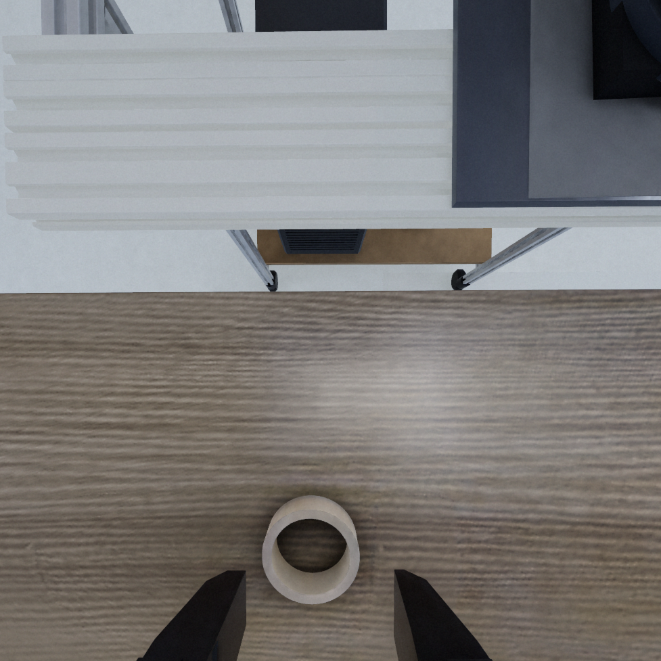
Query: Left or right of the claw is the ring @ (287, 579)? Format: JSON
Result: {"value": "left"}
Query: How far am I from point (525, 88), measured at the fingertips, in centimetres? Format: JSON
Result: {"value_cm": 21.9}
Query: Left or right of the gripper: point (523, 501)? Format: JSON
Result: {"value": "right"}
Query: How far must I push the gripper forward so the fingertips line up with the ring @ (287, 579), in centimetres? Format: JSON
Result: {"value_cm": 2.9}
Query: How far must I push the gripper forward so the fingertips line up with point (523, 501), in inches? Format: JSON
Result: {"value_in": 1.5}
